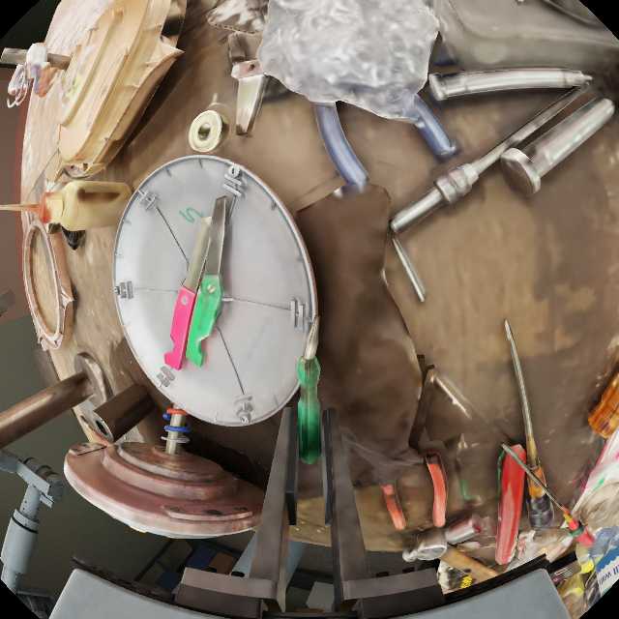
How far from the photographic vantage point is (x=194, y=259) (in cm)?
18.8

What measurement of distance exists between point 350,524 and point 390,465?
0.454 ft

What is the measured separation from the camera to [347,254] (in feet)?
0.492

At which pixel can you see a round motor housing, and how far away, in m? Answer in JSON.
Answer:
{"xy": [189, 507], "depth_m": 0.153}

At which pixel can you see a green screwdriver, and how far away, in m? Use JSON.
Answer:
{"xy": [309, 392], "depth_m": 0.125}

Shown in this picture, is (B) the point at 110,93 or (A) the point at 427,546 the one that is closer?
(B) the point at 110,93

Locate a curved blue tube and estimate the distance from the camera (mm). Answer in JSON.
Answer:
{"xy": [350, 173], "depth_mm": 141}

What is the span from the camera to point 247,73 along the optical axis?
0.490 ft

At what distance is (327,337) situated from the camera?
0.166 m

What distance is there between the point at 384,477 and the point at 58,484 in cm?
67.0

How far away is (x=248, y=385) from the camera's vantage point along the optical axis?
201 mm

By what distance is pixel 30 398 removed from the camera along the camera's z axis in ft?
0.758

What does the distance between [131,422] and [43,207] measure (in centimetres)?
22.8

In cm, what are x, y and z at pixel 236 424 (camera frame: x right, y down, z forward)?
(-5.5, 8.7, 19.7)

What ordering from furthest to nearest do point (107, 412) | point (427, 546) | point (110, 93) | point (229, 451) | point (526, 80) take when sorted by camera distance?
point (229, 451)
point (107, 412)
point (427, 546)
point (110, 93)
point (526, 80)

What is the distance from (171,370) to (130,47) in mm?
279

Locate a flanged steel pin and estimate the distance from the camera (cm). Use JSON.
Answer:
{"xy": [573, 131], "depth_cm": 8.7}

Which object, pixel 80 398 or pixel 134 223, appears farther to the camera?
pixel 80 398

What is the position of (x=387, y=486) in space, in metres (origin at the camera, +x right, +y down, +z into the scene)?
(0.064, 0.147, 0.196)

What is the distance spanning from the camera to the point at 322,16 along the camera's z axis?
9.2 centimetres

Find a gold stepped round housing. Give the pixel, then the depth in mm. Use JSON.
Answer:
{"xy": [109, 67], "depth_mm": 127}

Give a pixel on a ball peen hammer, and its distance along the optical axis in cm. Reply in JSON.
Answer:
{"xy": [431, 539], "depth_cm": 19.4}

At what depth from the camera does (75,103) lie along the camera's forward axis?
139 mm
